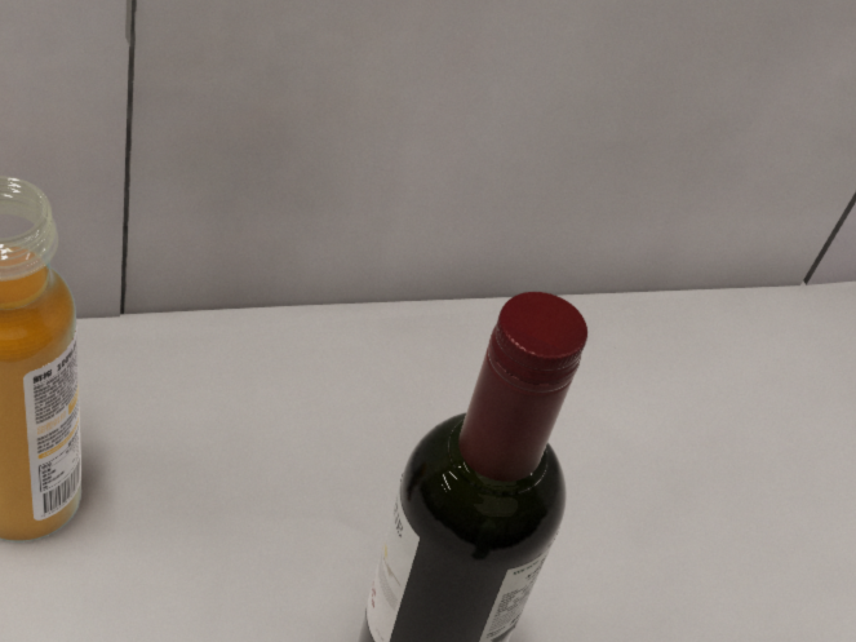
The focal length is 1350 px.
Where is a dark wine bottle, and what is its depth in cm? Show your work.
Location: (460, 514)
Edge pixels: (391, 514), (542, 568)
Apparent size = √((542 - 391)² + (568 - 514)²) = 160 px
True size ≈ 5.9 cm
Depth = focal length · true size / apparent size = 1350 · 5.9 / 160 = 49.8 cm
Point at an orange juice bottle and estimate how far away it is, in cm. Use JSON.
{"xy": [13, 344], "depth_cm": 51.8}
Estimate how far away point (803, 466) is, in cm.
72.2
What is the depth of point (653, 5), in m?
0.625
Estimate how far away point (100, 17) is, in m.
0.568
